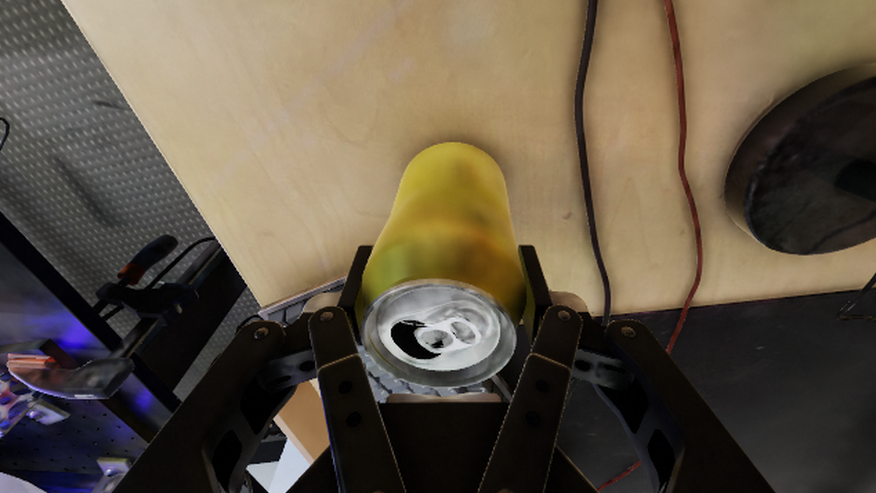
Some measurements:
- wrist-cam gripper alignment to the red mouse cable at pixel <677, 60>: Right: 12.5 cm and up: 7.5 cm.
- EE-frame delta to the black gooseneck microphone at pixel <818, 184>: Right: 22.1 cm, up: 0.8 cm and forward: 5.7 cm.
- the red mouse cable at pixel <677, 60> depth (from camera): 19.0 cm.
